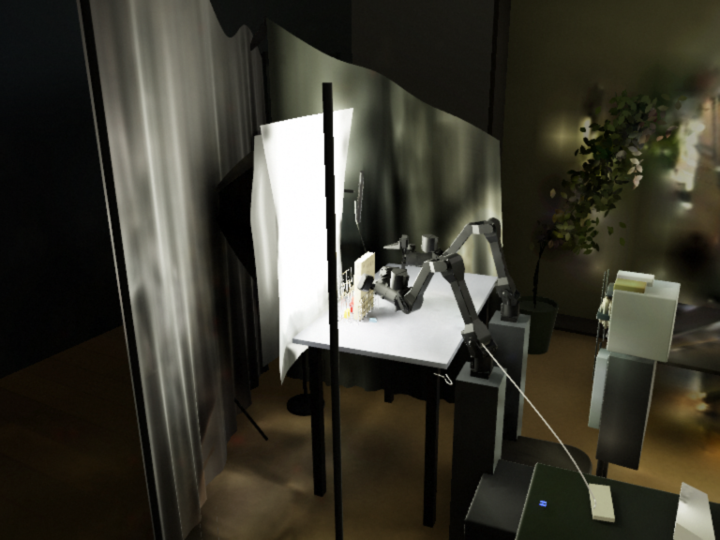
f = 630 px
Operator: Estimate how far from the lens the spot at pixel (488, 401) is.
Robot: Around 6.6 ft.
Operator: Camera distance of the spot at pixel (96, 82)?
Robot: Estimated at 5.1 ft.
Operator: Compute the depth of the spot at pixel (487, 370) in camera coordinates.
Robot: I'd estimate 6.7 ft.
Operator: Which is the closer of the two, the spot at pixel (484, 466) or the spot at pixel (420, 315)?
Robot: Should be the spot at pixel (484, 466).
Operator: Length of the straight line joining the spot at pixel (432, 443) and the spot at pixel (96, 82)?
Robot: My estimate is 5.4 ft.
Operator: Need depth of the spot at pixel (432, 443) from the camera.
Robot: Somewhere near 7.7 ft.
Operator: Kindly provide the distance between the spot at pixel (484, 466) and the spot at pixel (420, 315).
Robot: Best guess: 2.2 ft.
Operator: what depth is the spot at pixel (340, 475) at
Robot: The camera is 5.5 ft from the spot at pixel (340, 475).
